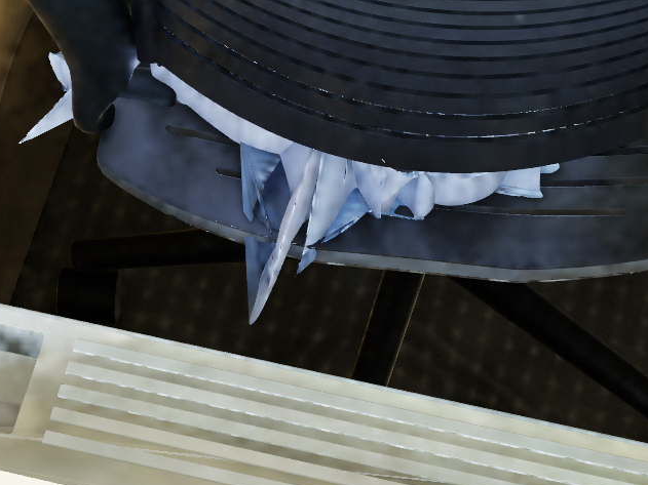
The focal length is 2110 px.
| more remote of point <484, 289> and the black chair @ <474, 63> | point <484, 289> |
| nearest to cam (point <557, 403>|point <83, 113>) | point <83, 113> |
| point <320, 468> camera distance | 1.30 m |
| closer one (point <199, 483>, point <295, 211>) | point <199, 483> |
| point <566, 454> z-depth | 1.31 m |
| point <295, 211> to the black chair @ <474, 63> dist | 0.22 m |
